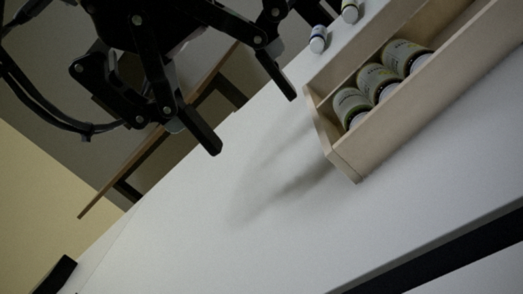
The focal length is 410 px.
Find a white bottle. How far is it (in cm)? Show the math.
Position in the image: (345, 105)
Opposite edges: (337, 116), (362, 93)
Apparent size = sqrt((362 - 337)**2 + (116 - 93)**2) = 34 px
Real size ~ 2.4 cm
Distance from the camera = focal length * real size / apparent size = 410 * 2.4 / 34 = 28.9 cm
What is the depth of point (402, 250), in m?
0.178
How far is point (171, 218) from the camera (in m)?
0.591
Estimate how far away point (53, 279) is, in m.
1.017
